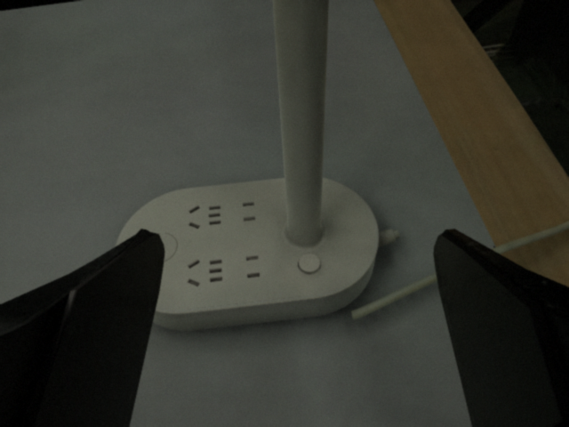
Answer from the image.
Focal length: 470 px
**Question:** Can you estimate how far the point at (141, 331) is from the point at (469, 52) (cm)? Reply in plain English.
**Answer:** Estimated: 47.7 cm.

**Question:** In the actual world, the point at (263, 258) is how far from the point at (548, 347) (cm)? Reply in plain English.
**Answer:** Close to 22.8 cm.

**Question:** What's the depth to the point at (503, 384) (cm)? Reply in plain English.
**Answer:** Maybe 10.2 cm.

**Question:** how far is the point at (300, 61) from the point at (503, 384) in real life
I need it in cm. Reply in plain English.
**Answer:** It's about 13.9 cm.

